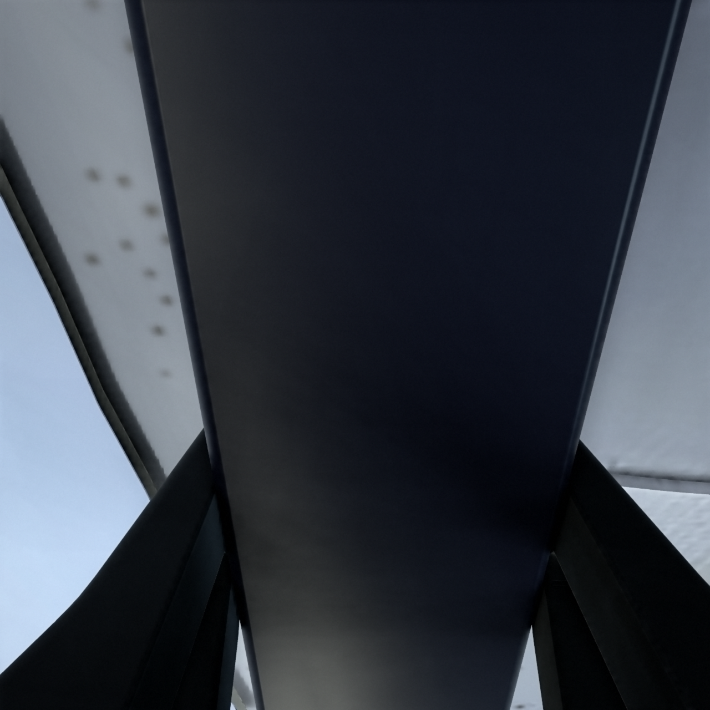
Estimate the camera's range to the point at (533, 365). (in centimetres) 7.0
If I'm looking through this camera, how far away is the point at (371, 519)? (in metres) 0.085
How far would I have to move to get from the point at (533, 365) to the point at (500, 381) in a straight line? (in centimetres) 0.3
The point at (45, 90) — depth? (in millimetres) 117
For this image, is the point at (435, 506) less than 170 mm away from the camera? Yes.
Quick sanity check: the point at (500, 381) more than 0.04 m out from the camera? Yes.
